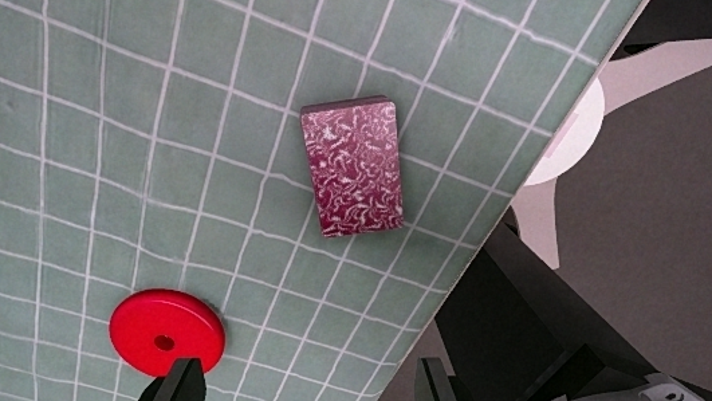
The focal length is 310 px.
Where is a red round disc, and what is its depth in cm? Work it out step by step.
Location: (145, 309)
Edges: (109, 333), (224, 333)
Size in pixels = 224 - 109 = 115 px
Real size ~ 9.6 cm
Depth = focal length * real size / size in pixels = 310 * 9.6 / 115 = 25.9 cm
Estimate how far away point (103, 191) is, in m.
0.23
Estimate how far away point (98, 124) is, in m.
0.21
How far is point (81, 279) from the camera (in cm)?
25.8
